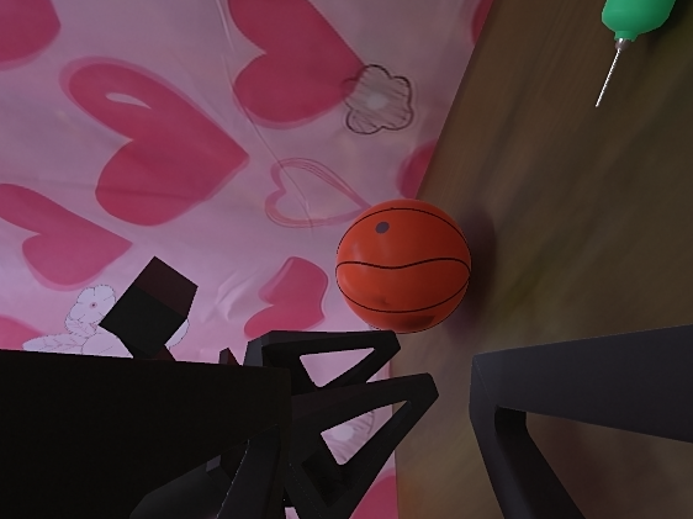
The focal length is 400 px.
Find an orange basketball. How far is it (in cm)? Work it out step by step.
Location: (423, 277)
Edge pixels: (355, 314), (451, 218)
Apparent span = √((451 - 355)² + (314 - 218)²) = 136 px
Physical span ≈ 12.0 cm
Distance = focal length × physical span / apparent span = 400 × 12.0 / 136 = 35.3 cm
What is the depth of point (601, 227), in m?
0.225
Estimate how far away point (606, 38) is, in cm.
23.6
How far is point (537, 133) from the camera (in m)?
0.299
